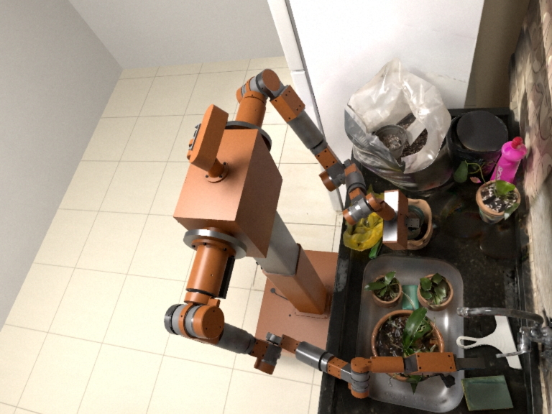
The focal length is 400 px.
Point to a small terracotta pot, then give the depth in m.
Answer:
[382, 295], 1.345 m

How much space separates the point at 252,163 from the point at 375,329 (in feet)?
2.294

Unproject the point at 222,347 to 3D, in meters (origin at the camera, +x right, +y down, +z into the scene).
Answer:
(-0.145, 0.382, 1.089)

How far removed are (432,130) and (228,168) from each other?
682 mm

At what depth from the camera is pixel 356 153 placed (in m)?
1.457

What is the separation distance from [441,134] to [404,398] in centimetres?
85.0

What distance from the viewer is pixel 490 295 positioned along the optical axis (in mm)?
1246

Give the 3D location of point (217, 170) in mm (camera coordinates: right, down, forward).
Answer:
(-146, -90, 999)

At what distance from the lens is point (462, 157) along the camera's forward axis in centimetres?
133.4

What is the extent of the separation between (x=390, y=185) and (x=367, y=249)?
0.272 metres

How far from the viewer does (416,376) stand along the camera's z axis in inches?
47.01

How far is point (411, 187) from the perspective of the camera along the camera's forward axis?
142.1cm

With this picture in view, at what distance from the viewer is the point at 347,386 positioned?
4.064 feet

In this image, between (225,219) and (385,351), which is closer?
(225,219)

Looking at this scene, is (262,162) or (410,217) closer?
(262,162)

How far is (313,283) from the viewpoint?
1.800 meters

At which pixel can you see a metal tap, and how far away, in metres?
(537,329), 0.958 metres

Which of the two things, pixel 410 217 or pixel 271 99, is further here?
pixel 410 217

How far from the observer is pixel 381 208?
1.057 m
